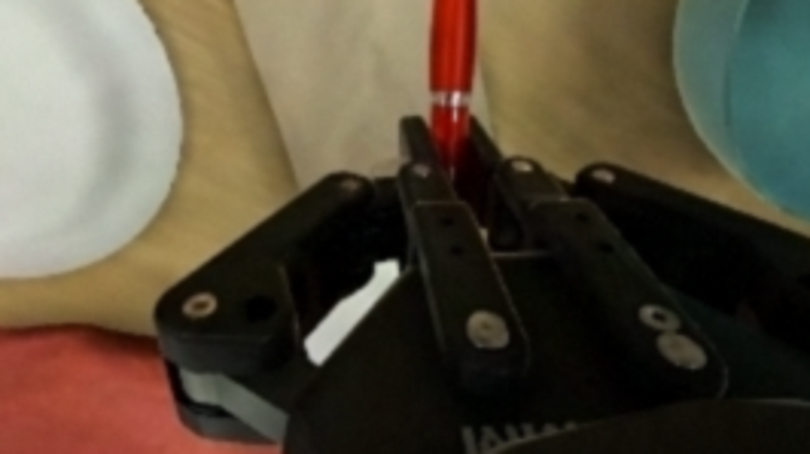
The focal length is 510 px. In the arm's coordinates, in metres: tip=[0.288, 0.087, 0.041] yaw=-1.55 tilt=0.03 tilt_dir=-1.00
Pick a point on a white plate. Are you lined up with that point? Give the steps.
White plate: at (47, 68)
Going straight down, the gripper lands at: (403, 79)
Error right in the picture: about -0.151 m
Error up in the picture: about 0.012 m
Picture right, in the arm's axes = (cos(yaw), sin(yaw)) = (cos(-1.55), sin(-1.55)) = (0.021, -1.000)
Picture up, in the arm's axes = (-sin(yaw), cos(yaw)) = (1.000, 0.021)
Move = error right * picture right + error up * picture up = -0.151 * (0.021, -1.000) + 0.012 * (1.000, 0.021) = (0.009, 0.151) m
Goal = tip + move = (0.288, 0.087) + (0.009, 0.151) = (0.297, 0.238) m
Distance to move = sqrt(0.009^2 + 0.151^2) = 0.151 m
Lined up (within 0.02 m)? 0.151 >= 0.02, so no
